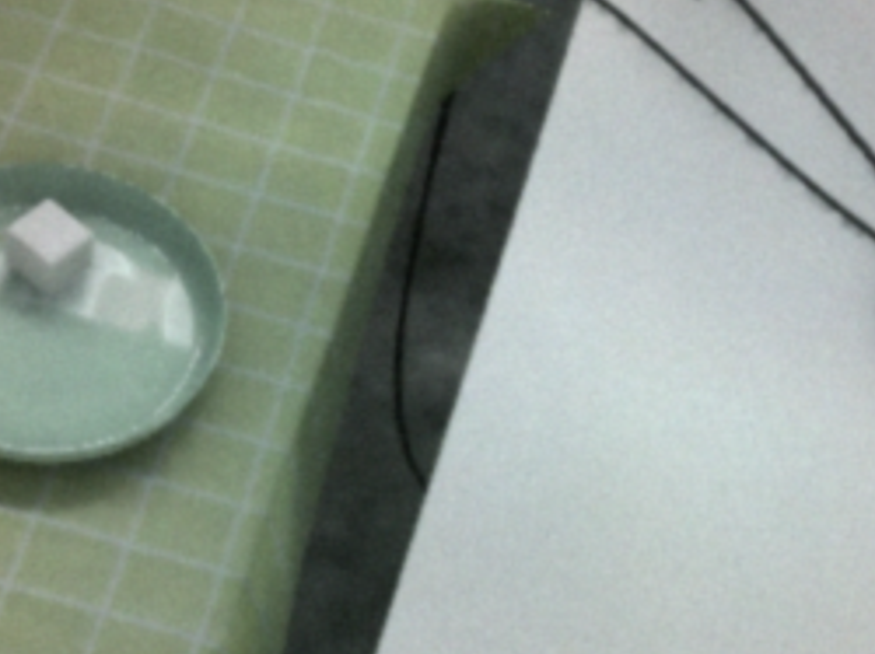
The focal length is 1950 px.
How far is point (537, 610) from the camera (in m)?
0.869
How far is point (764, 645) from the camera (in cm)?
88.0
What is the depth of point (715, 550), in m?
0.903
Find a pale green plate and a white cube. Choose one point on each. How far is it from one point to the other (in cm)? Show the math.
Pale green plate: pixel (12, 351), depth ≈ 99.7 cm
White cube: pixel (40, 246), depth ≈ 100.0 cm
Gap across the image ≈ 5.6 cm
Depth gap = 100.0 − 99.7 = 0.3 cm
Distance = √(gap across the image² + depth gap²) = √(5.6² + 0.3²) = 5.6 cm
